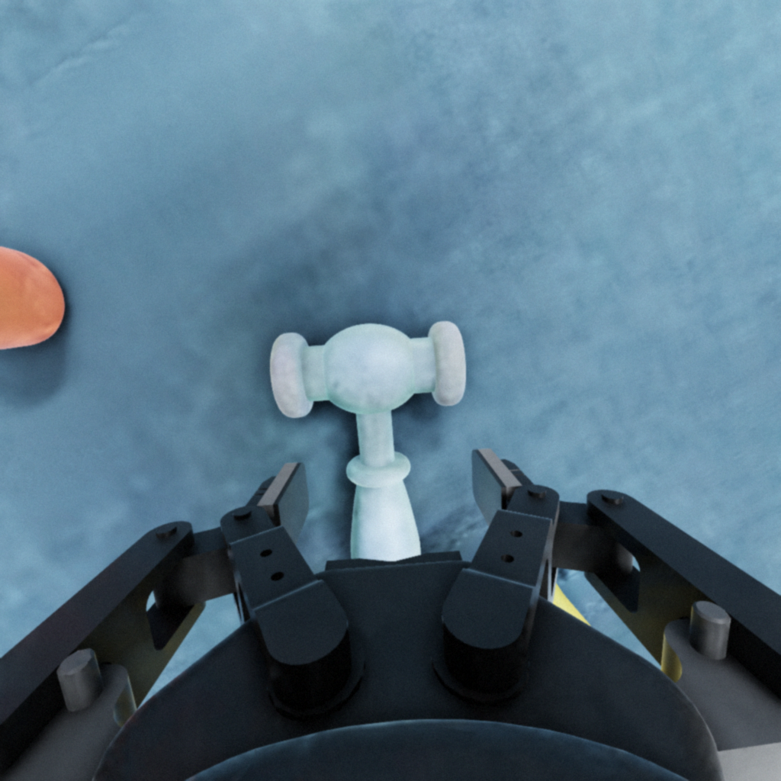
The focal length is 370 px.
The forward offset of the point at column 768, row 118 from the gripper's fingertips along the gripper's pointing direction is 2.4 cm.
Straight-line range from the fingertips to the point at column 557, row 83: 17.2 cm.
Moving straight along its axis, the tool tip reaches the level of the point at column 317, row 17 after 2.5 cm.
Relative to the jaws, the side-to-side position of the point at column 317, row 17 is 2.7 cm to the left.
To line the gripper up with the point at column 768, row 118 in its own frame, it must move 14.4 cm up.
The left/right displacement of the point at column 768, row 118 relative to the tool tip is 15.6 cm to the right.
